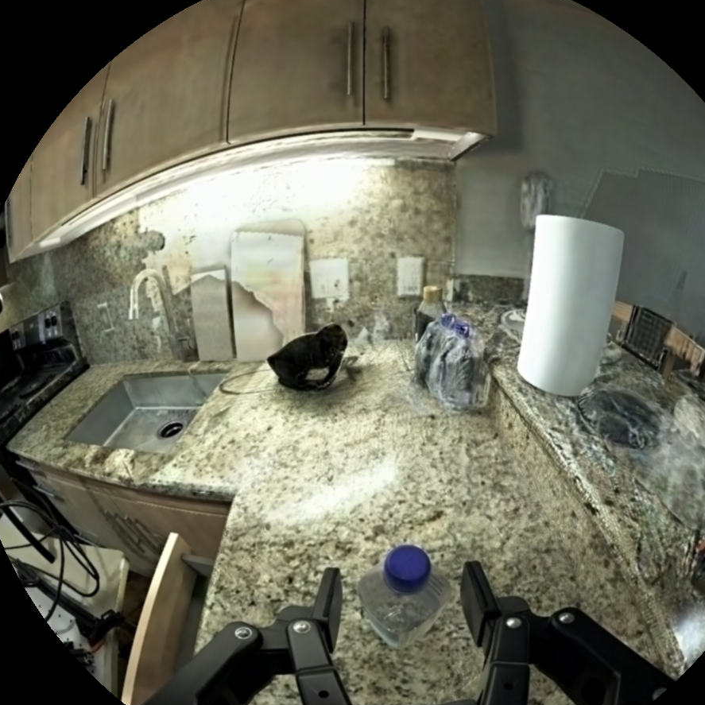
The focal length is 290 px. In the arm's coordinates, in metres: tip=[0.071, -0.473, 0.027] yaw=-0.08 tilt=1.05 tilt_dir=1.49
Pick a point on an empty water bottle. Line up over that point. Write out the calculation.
Empty water bottle: pixel (392, 625)
Spot straight below the gripper: (399, 614)
Offset right in the image ≈ -0.006 m
Offset up in the image ≈ -0.006 m
Image right, in the arm's axes = (cos(yaw), sin(yaw)) = (cos(-0.08), sin(-0.08)) = (0.997, -0.080)
Image up, in the arm's axes = (-sin(yaw), cos(yaw)) = (0.080, 0.997)
Move = offset right × image right + offset up × image up = -0.006 × (0.997, -0.080) + (-0.006) × (0.080, 0.997) = (-0.006, -0.006) m
Goal = tip + move = (0.071, -0.473) + (-0.006, -0.006) = (0.065, -0.479) m
Distance to move = √((-0.006)² + (-0.006)²) = 0.008 m
Already lined up (within 0.02 m)? 0.008 < 0.02, so yes
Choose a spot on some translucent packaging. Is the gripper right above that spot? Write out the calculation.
Translucent packaging: pixel (671, 447)
Spot straight below the gripper: (399, 614)
Offset right in the image ≈ 0.361 m
Offset up in the image ≈ 0.111 m
Image right, in the arm's axes = (cos(yaw), sin(yaw)) = (cos(-0.08), sin(-0.08)) = (0.997, -0.080)
Image up, in the arm's axes = (-sin(yaw), cos(yaw)) = (0.080, 0.997)
Move = offset right × image right + offset up × image up = 0.361 × (0.997, -0.080) + 0.111 × (0.080, 0.997) = (0.369, 0.082) m
Goal = tip + move = (0.071, -0.473) + (0.369, 0.082) = (0.440, -0.391) m
Distance to move = √(0.369² + 0.082²) = 0.378 m
Lined up (within 0.02 m)? 0.378 ≥ 0.02, so no
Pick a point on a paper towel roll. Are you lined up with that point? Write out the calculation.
Paper towel roll: pixel (567, 264)
Spot straight below the gripper: (399, 614)
Offset right in the image ≈ 0.257 m
Offset up in the image ≈ 0.326 m
Image right, in the arm's axes = (cos(yaw), sin(yaw)) = (cos(-0.08), sin(-0.08)) = (0.997, -0.080)
Image up, in the arm's axes = (-sin(yaw), cos(yaw)) = (0.080, 0.997)
Move = offset right × image right + offset up × image up = 0.257 × (0.997, -0.080) + 0.326 × (0.080, 0.997) = (0.282, 0.304) m
Goal = tip + move = (0.071, -0.473) + (0.282, 0.304) = (0.353, -0.169) m
Distance to move = √(0.282² + 0.304²) = 0.415 m
Lined up (within 0.02 m)? 0.415 ≥ 0.02, so no
